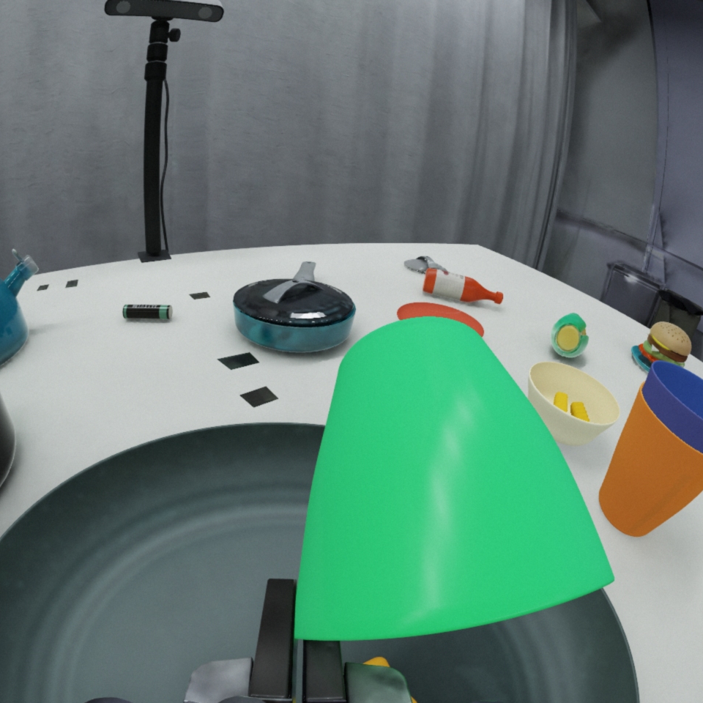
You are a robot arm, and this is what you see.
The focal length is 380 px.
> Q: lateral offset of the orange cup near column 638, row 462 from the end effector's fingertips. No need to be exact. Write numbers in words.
Right: eighteen centimetres.
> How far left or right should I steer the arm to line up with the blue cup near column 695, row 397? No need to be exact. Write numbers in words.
Right: twenty-five centimetres.
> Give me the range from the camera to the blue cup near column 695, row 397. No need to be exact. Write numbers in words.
Sixteen centimetres.
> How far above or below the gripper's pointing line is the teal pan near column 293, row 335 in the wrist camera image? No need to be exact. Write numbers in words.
Up: six centimetres.
